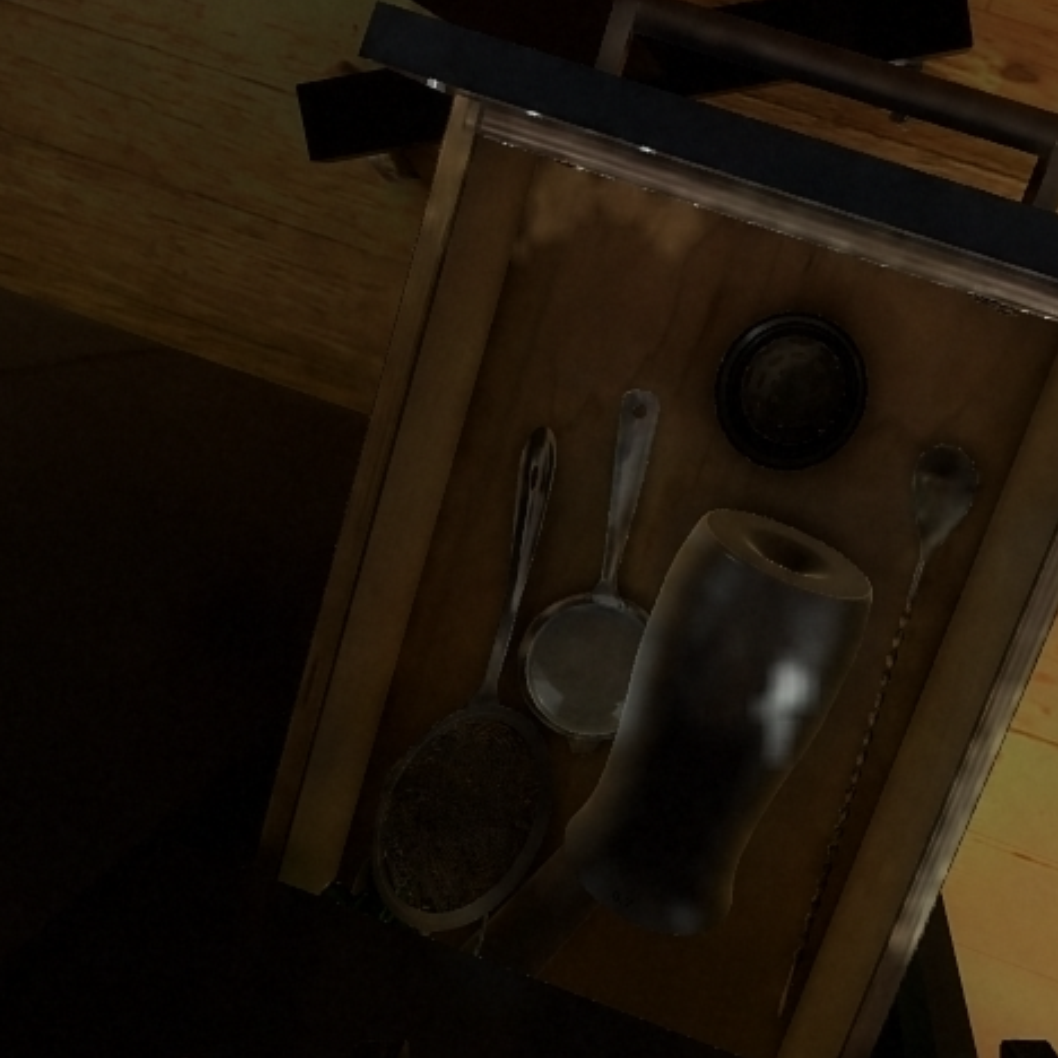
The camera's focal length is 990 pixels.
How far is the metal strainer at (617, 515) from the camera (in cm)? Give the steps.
Physical size: about 16.2 cm
Edges: (556, 731), (652, 393)
Size in the image = sqrt((652 - 556)^2 + (731 - 393)^2) = 351 px
Depth = focal length * physical size / size in the image = 990 * 16.2 / 351 = 45.7 cm
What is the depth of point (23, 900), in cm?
33.7
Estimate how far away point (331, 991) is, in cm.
34.7
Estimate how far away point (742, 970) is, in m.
0.494
